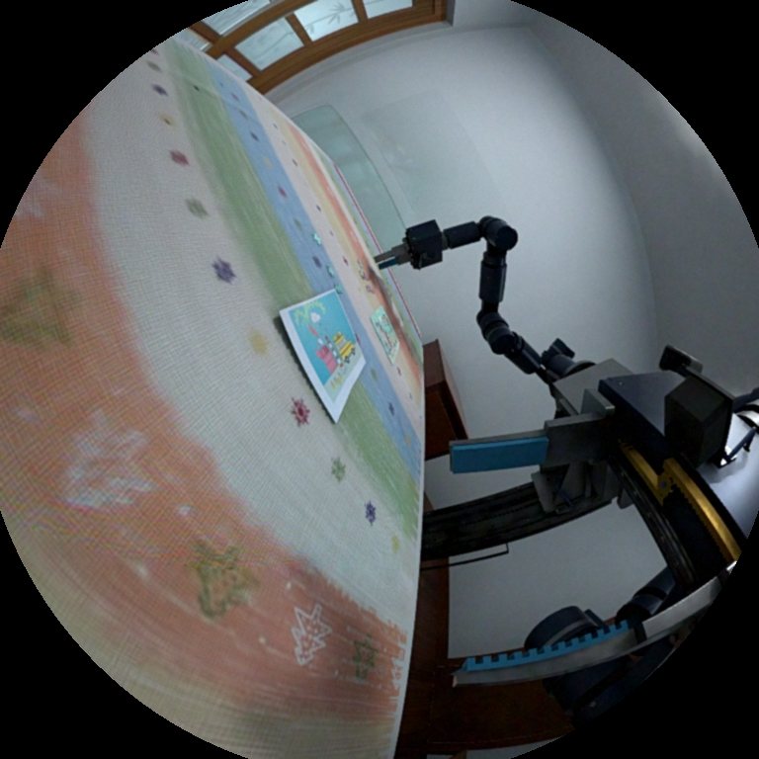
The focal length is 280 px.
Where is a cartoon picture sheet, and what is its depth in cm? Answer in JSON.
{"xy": [327, 366], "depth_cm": 26.7}
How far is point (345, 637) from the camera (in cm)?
13.3
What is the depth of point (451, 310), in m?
1.87
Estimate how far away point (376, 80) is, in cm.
116.4
